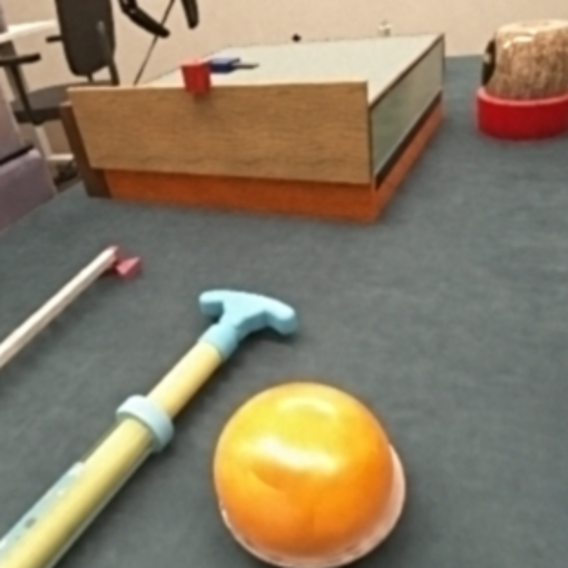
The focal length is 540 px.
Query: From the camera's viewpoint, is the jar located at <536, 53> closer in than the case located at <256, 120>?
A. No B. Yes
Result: A.
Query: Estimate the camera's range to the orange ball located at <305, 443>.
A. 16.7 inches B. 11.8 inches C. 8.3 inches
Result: C.
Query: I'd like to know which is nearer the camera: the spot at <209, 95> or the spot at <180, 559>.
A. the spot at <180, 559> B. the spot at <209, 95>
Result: A.
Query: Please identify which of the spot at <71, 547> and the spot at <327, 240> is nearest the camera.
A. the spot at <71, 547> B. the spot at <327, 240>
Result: A.
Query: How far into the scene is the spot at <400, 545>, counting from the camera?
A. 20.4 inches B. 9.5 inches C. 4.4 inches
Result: B.
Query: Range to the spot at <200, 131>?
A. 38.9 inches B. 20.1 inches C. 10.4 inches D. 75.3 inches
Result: B.
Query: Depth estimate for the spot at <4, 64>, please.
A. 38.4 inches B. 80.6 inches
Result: B.
